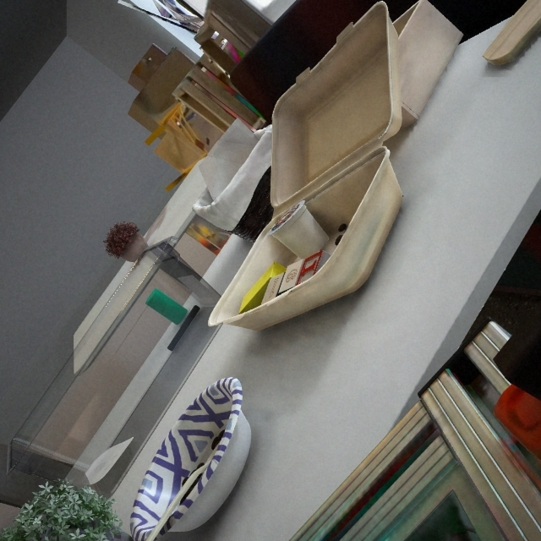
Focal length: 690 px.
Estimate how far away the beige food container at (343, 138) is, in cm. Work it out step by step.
Actual size: about 31.5 cm
Edges: (287, 319), (385, 3)
Size in the image = sqrt((385 - 287)^2 + (319 - 3)^2) = 331 px
Depth = focal length * actual size / size in the image = 690 * 31.5 / 331 = 65.7 cm
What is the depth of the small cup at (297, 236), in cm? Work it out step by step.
Actual size: about 3.9 cm
Edges: (287, 247), (315, 219)
Size in the image = sqrt((315 - 287)^2 + (247 - 219)^2) = 40 px
Depth = focal length * actual size / size in the image = 690 * 3.9 / 40 = 67.3 cm
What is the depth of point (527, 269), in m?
1.40
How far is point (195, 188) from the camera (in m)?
2.02
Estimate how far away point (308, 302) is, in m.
0.60
